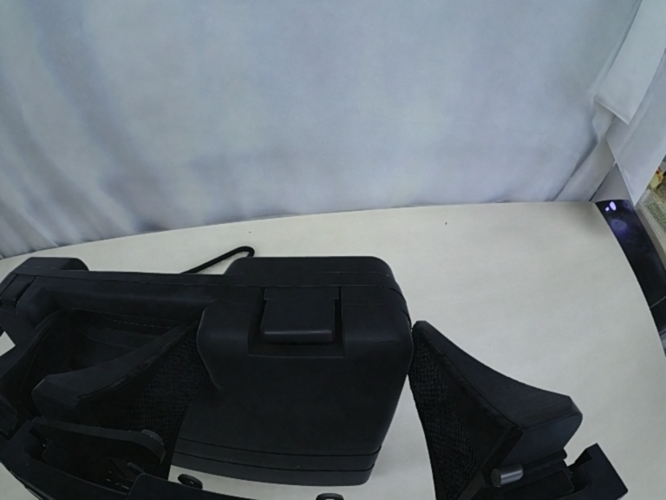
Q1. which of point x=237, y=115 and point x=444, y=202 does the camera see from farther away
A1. Point x=444, y=202

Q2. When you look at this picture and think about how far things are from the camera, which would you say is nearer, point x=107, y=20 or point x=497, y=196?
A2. Point x=107, y=20

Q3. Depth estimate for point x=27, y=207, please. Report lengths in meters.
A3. 0.286m

